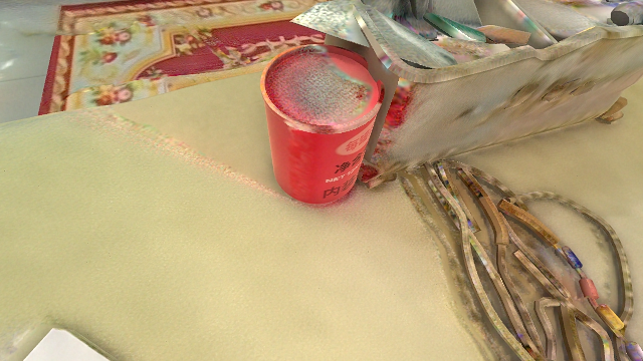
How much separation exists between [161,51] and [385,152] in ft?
3.488

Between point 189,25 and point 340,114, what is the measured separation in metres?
1.174

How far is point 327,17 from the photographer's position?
176 millimetres

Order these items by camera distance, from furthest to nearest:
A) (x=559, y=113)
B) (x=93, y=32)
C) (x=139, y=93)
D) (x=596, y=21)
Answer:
(x=93, y=32) > (x=139, y=93) > (x=559, y=113) > (x=596, y=21)

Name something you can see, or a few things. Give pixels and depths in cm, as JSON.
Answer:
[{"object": "beaded cords", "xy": [502, 233], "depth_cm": 21.0}, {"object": "red container", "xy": [301, 80], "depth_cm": 17.1}]

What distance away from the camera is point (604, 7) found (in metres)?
0.207

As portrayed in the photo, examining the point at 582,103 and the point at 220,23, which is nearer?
the point at 582,103

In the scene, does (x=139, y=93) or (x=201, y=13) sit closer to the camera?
(x=139, y=93)

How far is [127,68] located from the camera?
3.073 ft

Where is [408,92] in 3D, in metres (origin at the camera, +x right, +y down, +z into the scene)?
(0.048, -0.049, 0.162)

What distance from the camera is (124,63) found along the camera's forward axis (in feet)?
3.110

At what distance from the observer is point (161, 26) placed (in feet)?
3.484

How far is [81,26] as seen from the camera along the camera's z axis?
103.2 cm

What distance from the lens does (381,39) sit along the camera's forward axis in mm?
165

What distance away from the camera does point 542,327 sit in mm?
185

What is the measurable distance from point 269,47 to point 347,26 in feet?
3.172

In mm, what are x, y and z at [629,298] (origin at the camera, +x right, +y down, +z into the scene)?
(209, 80, 197)

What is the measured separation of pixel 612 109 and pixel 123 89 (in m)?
1.094
